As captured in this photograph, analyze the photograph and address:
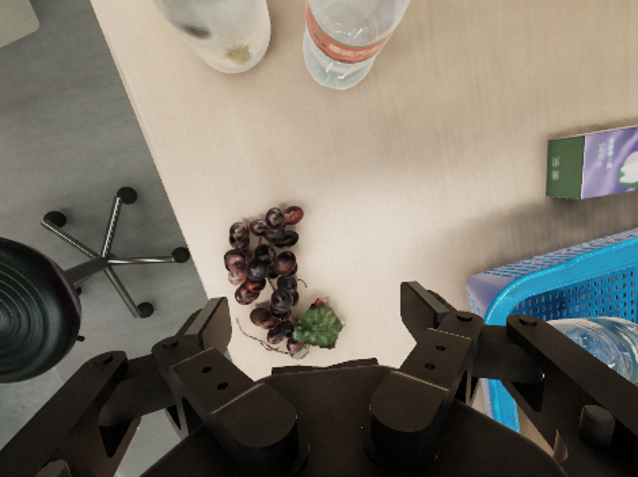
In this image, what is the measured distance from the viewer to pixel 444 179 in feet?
0.967

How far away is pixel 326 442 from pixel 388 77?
290 millimetres

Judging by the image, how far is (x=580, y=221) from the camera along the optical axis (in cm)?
31.3

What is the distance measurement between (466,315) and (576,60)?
1.052 feet

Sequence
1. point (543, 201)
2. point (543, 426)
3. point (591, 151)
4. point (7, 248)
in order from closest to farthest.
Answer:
point (543, 426) → point (591, 151) → point (543, 201) → point (7, 248)

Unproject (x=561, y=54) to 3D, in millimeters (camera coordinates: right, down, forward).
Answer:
(223, -169, 276)

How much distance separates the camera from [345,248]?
304 millimetres

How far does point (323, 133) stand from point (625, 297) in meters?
0.385

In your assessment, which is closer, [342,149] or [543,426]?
[543,426]

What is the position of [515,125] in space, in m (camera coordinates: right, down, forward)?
(0.189, -0.109, 0.287)

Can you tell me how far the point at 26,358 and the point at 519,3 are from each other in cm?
96.2

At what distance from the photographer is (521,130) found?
0.948 ft

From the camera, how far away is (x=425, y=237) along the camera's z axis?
307 mm

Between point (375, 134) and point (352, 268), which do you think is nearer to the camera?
point (375, 134)

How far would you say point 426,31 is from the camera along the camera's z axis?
26.5 centimetres

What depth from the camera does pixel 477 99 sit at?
0.280m

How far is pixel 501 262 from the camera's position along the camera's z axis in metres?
0.318
